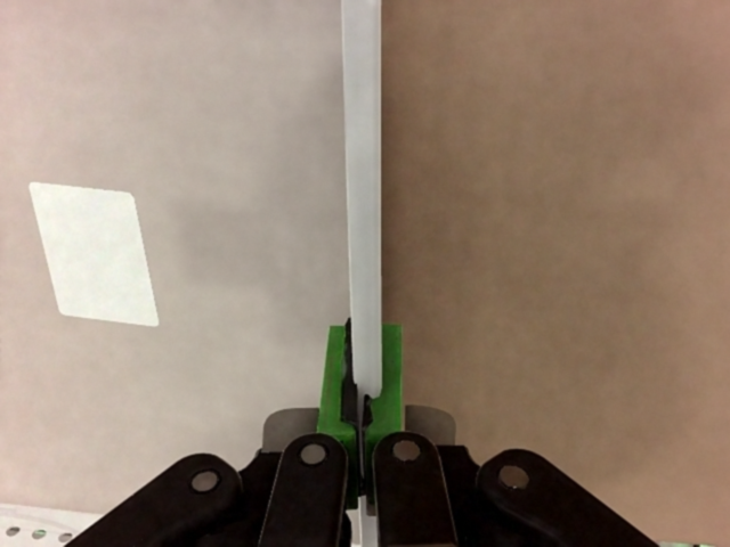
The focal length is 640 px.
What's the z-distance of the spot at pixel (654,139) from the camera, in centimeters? ~19.6 cm.
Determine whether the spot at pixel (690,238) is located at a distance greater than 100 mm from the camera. Yes.
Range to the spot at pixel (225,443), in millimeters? ~250 mm.
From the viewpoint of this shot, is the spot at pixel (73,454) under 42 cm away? Yes.
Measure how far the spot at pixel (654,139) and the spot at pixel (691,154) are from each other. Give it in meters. ~0.013 m.
